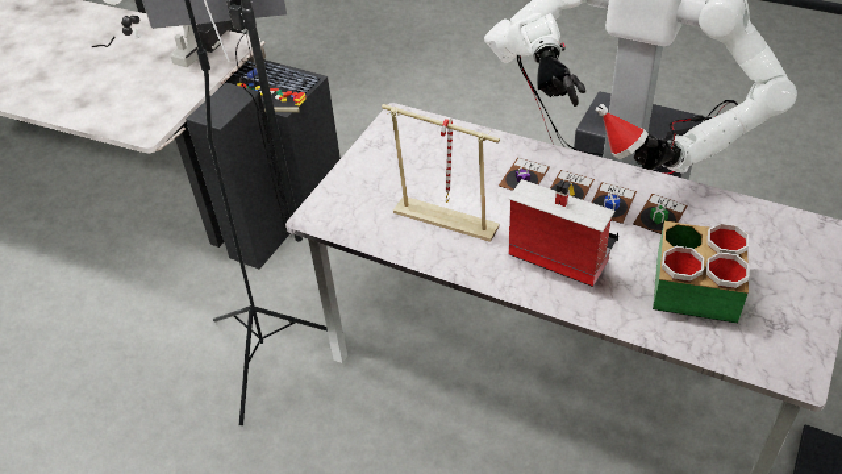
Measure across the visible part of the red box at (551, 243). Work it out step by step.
Physical size ≈ 29.3 cm
Edges: (509, 236), (610, 253)
Size in the image = √((610 - 509)² + (253 - 236)²) = 102 px
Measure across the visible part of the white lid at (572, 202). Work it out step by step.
Physical size ≈ 27.5 cm
Edges: (518, 184), (611, 216)
Size in the image = √((611 - 518)² + (216 - 184)²) = 98 px
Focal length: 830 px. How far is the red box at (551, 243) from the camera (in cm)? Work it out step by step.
Depth = focal length · physical size / size in the image = 830 · 29.3 / 102 = 238.4 cm
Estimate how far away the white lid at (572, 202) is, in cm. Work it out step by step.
Depth = focal length · physical size / size in the image = 830 · 27.5 / 98 = 232.9 cm
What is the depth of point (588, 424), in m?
2.885
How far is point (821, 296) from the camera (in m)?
2.286
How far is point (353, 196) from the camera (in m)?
2.675
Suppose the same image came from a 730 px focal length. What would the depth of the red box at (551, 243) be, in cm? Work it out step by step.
Depth = focal length · physical size / size in the image = 730 · 29.3 / 102 = 209.7 cm
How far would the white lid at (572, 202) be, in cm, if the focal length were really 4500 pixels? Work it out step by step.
Depth = focal length · physical size / size in the image = 4500 · 27.5 / 98 = 1262.8 cm
